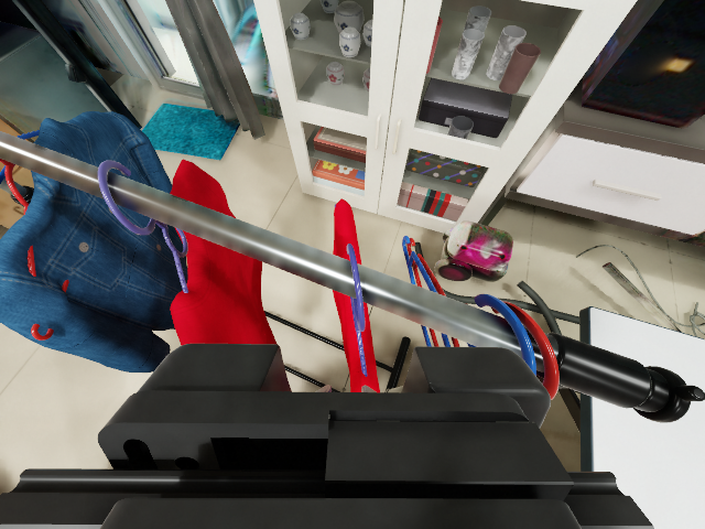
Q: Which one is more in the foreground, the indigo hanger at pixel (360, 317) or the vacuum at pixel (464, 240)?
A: the indigo hanger
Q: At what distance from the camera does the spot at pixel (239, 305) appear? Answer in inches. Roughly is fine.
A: roughly 16 inches
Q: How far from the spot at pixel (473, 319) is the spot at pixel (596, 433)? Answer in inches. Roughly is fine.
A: roughly 12 inches
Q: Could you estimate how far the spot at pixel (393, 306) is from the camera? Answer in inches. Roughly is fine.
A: roughly 7 inches
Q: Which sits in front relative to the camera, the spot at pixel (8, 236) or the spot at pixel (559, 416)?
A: the spot at pixel (8, 236)
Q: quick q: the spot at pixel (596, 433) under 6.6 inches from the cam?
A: no
